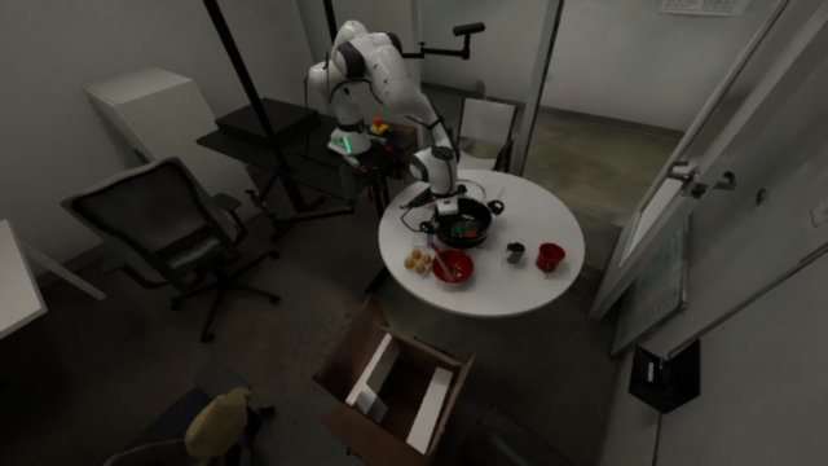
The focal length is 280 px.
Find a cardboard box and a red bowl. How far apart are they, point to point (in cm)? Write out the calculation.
Cardboard box: pixel (361, 366), depth ≈ 84.4 cm
Red bowl: pixel (456, 258), depth ≈ 114.9 cm
Offset across the image ≈ 44.1 cm
Depth offset = 114.9 − 84.4 = 30.5 cm
Distance = √(offset across the image² + depth offset²) = √(44.1² + 30.5²) = 53.6 cm
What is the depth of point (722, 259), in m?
1.012
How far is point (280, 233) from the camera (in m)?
2.233
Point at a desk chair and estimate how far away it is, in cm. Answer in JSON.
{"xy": [136, 215], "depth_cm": 127.3}
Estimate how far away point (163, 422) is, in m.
1.024
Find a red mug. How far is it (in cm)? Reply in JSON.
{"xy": [544, 259], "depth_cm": 106.5}
